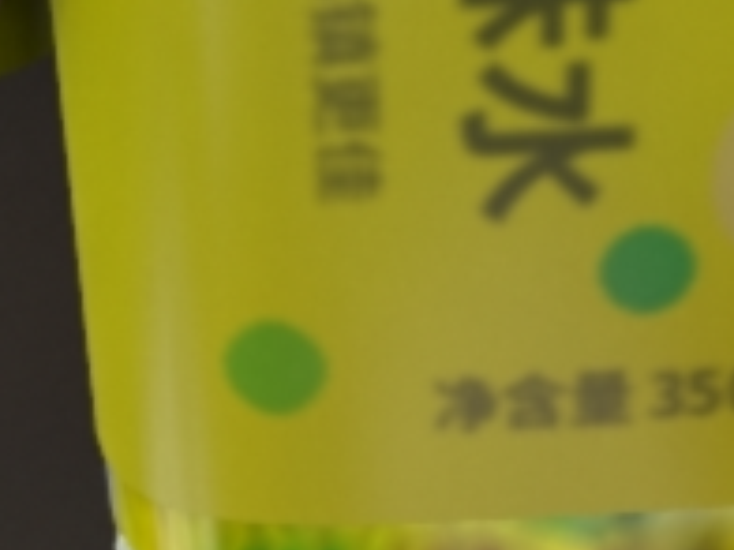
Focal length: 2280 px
Q1. Taking 7.6 cm as the threshold, is the spot at pixel (x=189, y=162) beyond it from the camera?
A1. yes

Q2. Is distance camera to the spot at pixel (x=50, y=518) smaller than 10 cm?
A2. no

Q3. Depth reading at the spot at pixel (x=170, y=147) in cm? Leave out the unit.
A3. 12.3

Q4. For this image, determine the depth of the spot at pixel (x=293, y=24). (Unit: cm) Leave out the unit.
A4. 11.8

Q5. Order the spot at pixel (x=43, y=480) and the spot at pixel (x=140, y=383) by distance to the camera: which is closest?
A5. spot at pixel (x=140, y=383)

Q6. The spot at pixel (x=102, y=9) is how far from the camera in cm? Leave out the unit.
A6. 12.2

